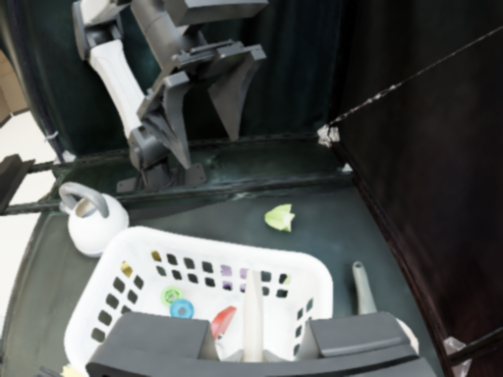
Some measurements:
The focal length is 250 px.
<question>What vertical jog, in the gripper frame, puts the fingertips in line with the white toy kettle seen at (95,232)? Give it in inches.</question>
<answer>Go 0.9in down.</answer>
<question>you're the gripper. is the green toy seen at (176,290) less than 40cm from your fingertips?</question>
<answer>yes</answer>
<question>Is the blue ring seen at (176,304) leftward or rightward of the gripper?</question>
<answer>Left, as far as I can tell.</answer>
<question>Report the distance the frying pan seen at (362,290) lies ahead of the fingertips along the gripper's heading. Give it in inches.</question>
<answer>Looks like 6.8in.</answer>
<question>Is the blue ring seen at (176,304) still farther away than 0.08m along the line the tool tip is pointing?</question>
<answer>yes</answer>
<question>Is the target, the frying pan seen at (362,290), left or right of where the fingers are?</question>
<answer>I'd say right.</answer>
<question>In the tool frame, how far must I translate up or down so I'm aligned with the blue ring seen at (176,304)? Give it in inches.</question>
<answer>Go 3.7in down.</answer>
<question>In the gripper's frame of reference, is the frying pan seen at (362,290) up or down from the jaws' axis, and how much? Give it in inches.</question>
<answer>It's 3.3in down.</answer>
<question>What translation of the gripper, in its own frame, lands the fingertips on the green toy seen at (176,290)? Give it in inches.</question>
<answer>It's 4.4in left, 3.6in down and 7.4in forward.</answer>
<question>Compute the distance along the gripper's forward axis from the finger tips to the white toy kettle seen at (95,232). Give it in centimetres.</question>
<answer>It's 23.1cm.</answer>
